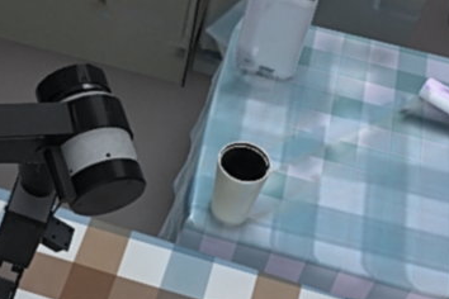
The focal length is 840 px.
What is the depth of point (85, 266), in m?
1.182
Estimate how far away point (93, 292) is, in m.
1.157
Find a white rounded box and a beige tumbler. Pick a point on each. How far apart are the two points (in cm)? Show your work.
White rounded box: at (261, 48), depth: about 152.2 cm
Beige tumbler: at (242, 160), depth: about 131.8 cm
Gap across the image: about 20.8 cm
Depth gap = 152.2 - 131.8 = 20.4 cm
Total distance = sqrt(gap across the image^2 + depth gap^2) = sqrt(20.8^2 + 20.4^2) = 29.1 cm
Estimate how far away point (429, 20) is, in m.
2.276
